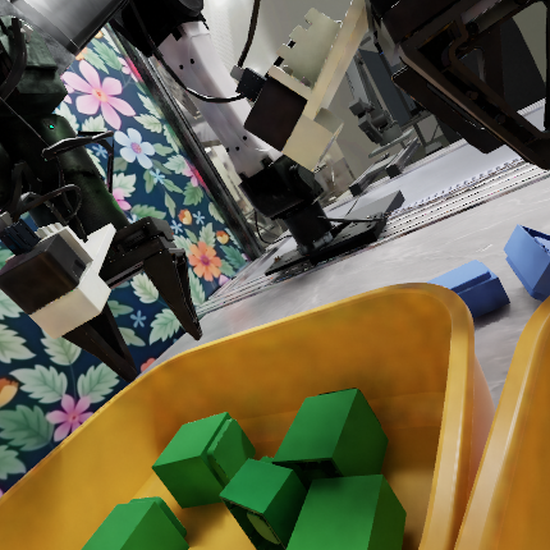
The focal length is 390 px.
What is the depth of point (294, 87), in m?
0.194
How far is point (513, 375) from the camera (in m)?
0.094
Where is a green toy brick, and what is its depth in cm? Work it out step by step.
Position in the image: (220, 447)
Edge pixels: (175, 500), (234, 419)
Size in pixels = sqrt((234 - 175)^2 + (500 - 419)^2) = 100 px
Physical size ≈ 5.5 cm
Distance from the camera = focal length * physical size / size in pixels = 390 * 5.5 / 100 = 21.4 cm
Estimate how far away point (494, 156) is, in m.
0.640
